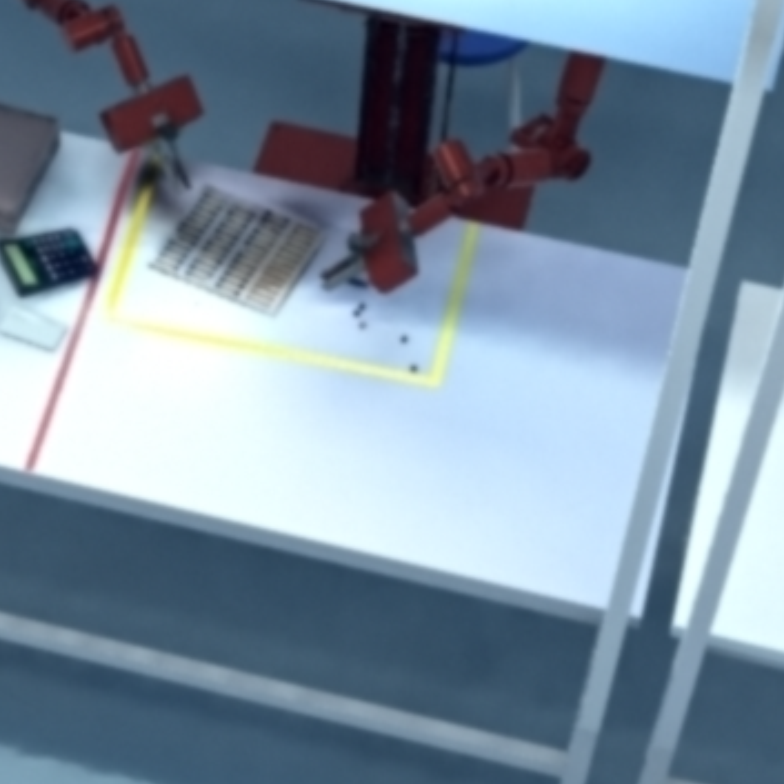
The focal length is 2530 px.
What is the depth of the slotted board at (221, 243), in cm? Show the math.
Real size ≈ 24.3 cm
Endpoints: (175, 225), (301, 275)
Size in pixels = √((301 − 175)² + (275 − 225)²) = 136 px
Depth = focal length × real size / size in pixels = 2530 × 24.3 / 136 = 452.1 cm
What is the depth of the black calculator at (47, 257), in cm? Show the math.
Real size ≈ 15.1 cm
Endpoints: (4, 271), (85, 246)
Size in pixels = √((85 − 4)² + (271 − 246)²) = 85 px
Depth = focal length × real size / size in pixels = 2530 × 15.1 / 85 = 449.4 cm
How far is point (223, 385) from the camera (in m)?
4.209
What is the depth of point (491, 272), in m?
4.383
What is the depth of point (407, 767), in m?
4.616
